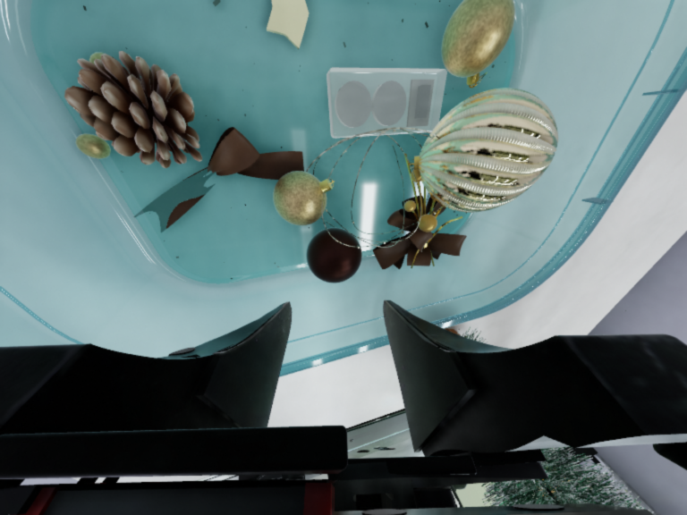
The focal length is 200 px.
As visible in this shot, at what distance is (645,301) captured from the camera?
1.696ft

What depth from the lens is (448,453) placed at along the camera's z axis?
0.274ft

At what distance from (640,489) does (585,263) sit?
79.4cm

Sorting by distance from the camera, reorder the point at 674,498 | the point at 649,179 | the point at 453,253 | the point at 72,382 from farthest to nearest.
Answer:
the point at 674,498, the point at 649,179, the point at 453,253, the point at 72,382

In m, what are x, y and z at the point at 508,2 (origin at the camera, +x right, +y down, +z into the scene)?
(0.091, -0.140, 0.109)

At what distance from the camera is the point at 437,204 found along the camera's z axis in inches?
7.50

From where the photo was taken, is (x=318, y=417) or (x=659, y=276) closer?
(x=318, y=417)

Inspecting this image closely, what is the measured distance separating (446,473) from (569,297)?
564 mm

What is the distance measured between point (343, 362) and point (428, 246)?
22.3cm

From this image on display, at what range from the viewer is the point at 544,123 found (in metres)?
0.112

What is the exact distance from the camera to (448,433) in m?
0.069

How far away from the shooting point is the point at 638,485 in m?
0.567

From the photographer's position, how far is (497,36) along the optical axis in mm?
115

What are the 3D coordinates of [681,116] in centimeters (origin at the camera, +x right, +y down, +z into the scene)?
(40.9, -17.1, 24.1)

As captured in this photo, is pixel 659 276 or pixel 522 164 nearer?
pixel 522 164

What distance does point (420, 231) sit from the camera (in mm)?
177

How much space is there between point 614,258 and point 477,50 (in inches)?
20.52
